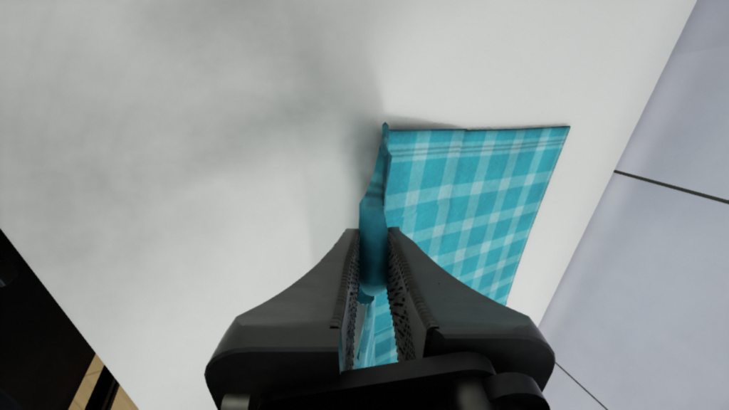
* **more distant of pixel (476,258) / pixel (134,38):** pixel (476,258)
* **more distant of pixel (512,245) / pixel (251,131):** pixel (512,245)
* **more distant of pixel (594,102) / pixel (489,59):** pixel (594,102)
* **pixel (6,103) camera distance (metres):** 0.11
